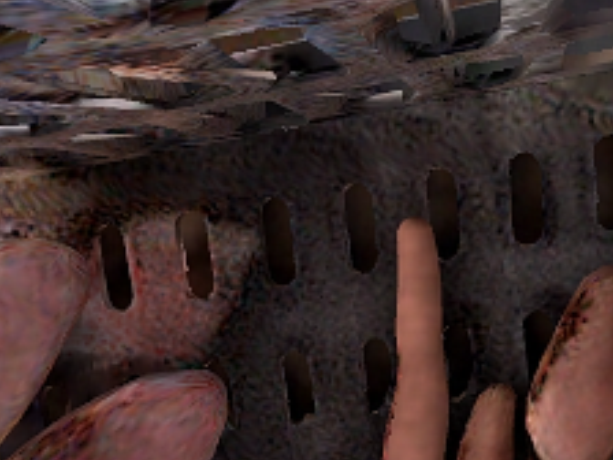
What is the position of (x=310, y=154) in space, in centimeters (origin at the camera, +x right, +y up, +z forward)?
(0.1, 1.9, 21.7)

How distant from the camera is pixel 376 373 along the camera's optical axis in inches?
9.14

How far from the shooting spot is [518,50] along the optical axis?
14.4 centimetres

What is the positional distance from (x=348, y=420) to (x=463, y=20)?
119mm

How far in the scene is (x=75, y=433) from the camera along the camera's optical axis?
194 mm

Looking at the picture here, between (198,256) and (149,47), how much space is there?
0.477 ft

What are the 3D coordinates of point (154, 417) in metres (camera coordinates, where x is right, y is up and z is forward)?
(-0.033, -0.042, 0.190)

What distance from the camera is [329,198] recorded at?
0.218 metres

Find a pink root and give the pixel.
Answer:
(17,340)

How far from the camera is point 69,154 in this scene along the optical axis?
210 millimetres

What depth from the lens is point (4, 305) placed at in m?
0.191

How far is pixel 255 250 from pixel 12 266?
0.060 metres

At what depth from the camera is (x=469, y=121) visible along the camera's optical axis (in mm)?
209

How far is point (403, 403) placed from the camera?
20.5cm

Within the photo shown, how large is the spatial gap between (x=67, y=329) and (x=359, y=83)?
95mm
